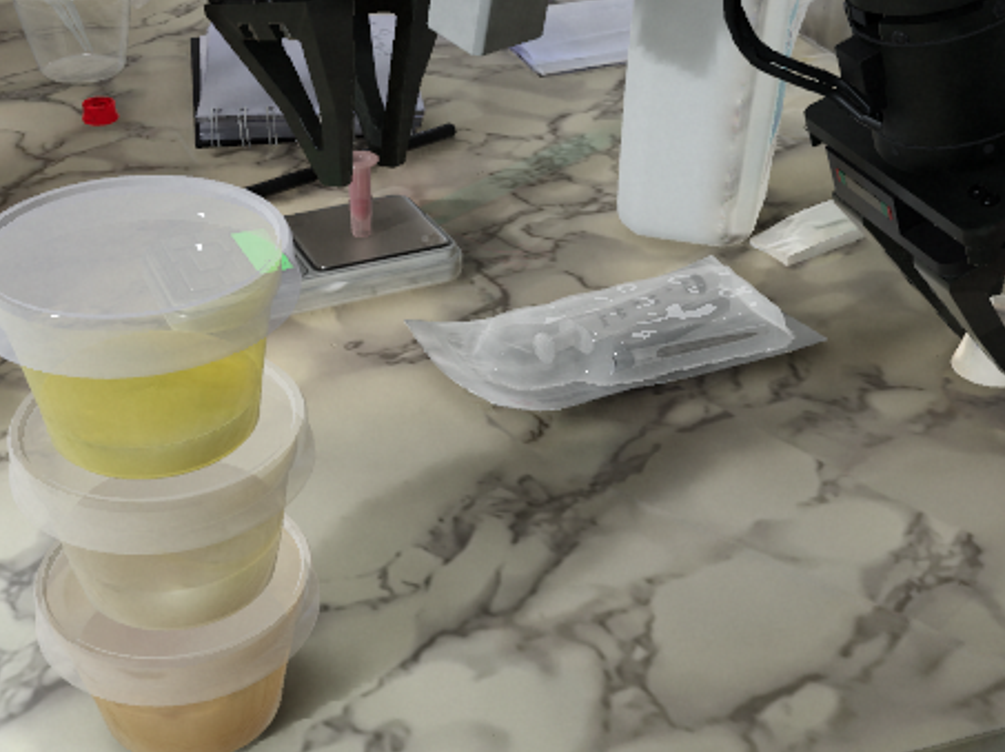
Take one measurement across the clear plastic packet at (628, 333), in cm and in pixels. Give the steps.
Actual span: about 12.8 cm
Opposite edges: (444, 372), (772, 303)
Span in the image = sqrt((772 - 444)^2 + (372 - 303)^2) = 335 px
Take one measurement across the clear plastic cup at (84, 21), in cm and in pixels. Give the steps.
Actual span: about 5.5 cm
Opposite edges: (20, 21), (128, 21)
Span in the image = 128 - 20 = 108 px
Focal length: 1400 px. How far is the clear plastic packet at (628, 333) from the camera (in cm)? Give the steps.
Distance from the camera = focal length * actual span / span in the image = 1400 * 12.8 / 335 = 53.5 cm
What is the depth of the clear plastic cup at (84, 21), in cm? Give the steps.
Distance from the camera = focal length * actual span / span in the image = 1400 * 5.5 / 108 = 71.3 cm
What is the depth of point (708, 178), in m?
0.573
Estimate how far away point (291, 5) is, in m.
0.486
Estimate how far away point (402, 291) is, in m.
0.561
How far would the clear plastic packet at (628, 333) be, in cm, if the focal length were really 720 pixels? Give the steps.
Distance from the camera = focal length * actual span / span in the image = 720 * 12.8 / 335 = 27.5 cm
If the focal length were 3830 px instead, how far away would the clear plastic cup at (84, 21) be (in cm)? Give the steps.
Distance from the camera = focal length * actual span / span in the image = 3830 * 5.5 / 108 = 195.0 cm
